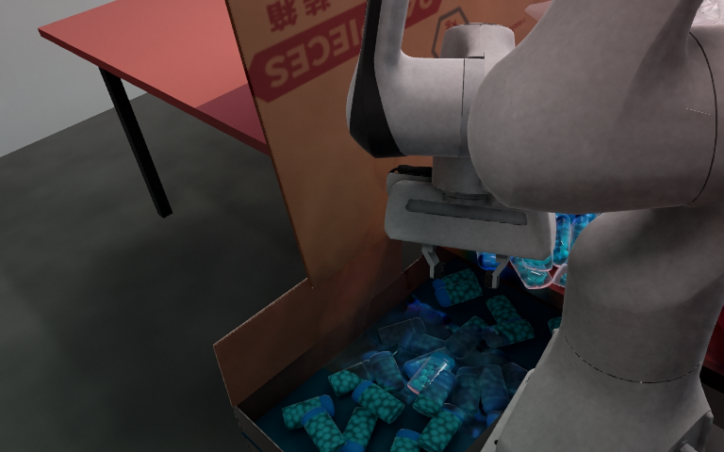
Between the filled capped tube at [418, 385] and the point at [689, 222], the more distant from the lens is the filled capped tube at [418, 385].
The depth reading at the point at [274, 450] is 788 mm.
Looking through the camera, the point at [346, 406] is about 881 mm away.
